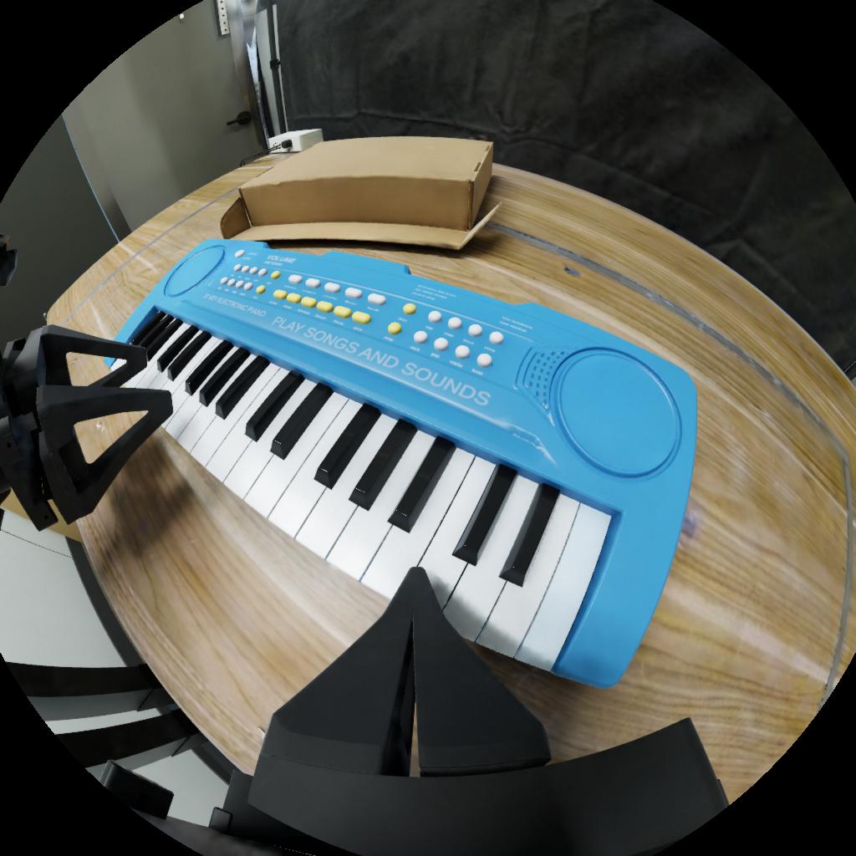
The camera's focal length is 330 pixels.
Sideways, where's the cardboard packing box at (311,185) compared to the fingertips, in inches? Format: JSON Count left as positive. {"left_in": 4.7}
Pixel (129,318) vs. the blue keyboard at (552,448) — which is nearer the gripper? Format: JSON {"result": "blue keyboard"}
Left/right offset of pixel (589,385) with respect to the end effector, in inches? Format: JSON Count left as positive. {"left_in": -3.0}
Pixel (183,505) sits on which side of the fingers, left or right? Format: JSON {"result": "left"}
